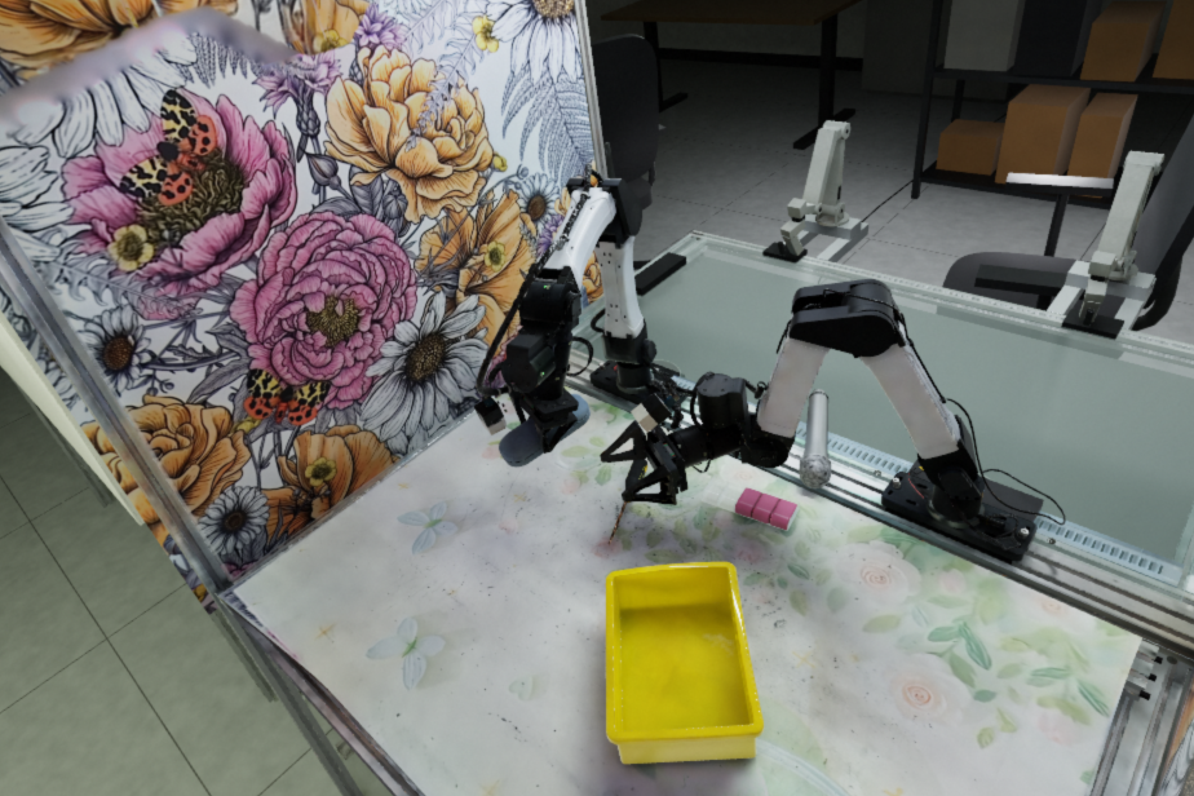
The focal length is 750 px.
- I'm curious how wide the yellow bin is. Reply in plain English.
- Looks like 17.6 cm.
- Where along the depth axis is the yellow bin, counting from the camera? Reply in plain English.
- Roughly 96.3 cm.
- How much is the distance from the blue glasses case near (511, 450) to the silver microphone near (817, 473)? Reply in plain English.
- roughly 48.6 cm
